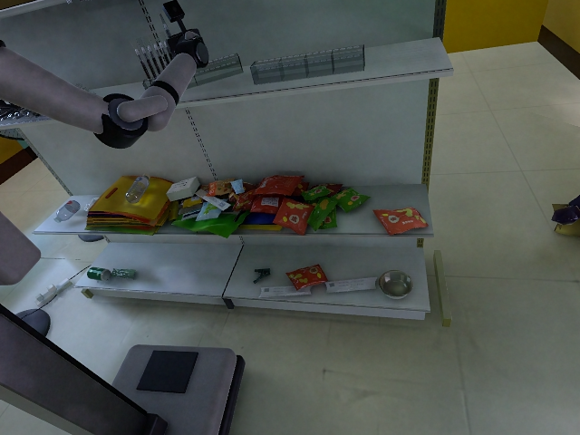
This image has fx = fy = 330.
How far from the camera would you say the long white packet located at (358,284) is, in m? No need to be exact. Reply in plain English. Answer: From the lens, the long white packet located at (358,284) is about 1.4 metres away.
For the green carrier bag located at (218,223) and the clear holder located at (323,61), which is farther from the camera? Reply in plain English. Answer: For the green carrier bag located at (218,223) versus the clear holder located at (323,61), the deeper object is the green carrier bag.
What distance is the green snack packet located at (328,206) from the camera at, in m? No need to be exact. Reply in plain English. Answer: The camera's distance to the green snack packet located at (328,206) comes out to 1.2 metres.
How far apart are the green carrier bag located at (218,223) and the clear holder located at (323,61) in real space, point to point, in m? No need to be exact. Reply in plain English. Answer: As the crow flies, the green carrier bag located at (218,223) to the clear holder located at (323,61) is 0.7 metres.
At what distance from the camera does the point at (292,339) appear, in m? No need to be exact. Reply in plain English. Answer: The point at (292,339) is at a depth of 1.4 metres.
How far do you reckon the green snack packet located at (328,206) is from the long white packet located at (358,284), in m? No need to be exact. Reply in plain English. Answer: The green snack packet located at (328,206) and the long white packet located at (358,284) sit about 0.4 metres from each other.
